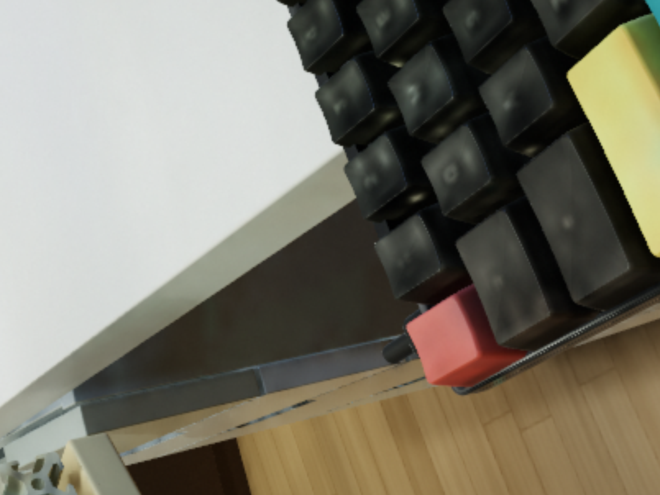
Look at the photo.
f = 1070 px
Which of point (536, 435) or point (255, 363) is the shorter distance from the camera?
[A] point (255, 363)
[B] point (536, 435)
[A] point (255, 363)
How far is point (598, 386) from me, looking through this camera?
[A] 1165 millimetres
[B] 2020 millimetres
[C] 3500 millimetres
[D] 672 millimetres
[A] 1165 millimetres
Using depth, how far is point (598, 386) from point (137, 154)?
[A] 876 millimetres
[B] 2940 millimetres
[C] 1604 millimetres
[A] 876 millimetres
Looking at this photo, is point (253, 59) or point (137, 154) farther from where the picture was taken?
[A] point (253, 59)
[B] point (137, 154)
[B] point (137, 154)
Camera-to-point (450, 161) range?
[A] 356 millimetres
[B] 214 millimetres
[C] 984 millimetres
[D] 592 millimetres
[B] 214 millimetres
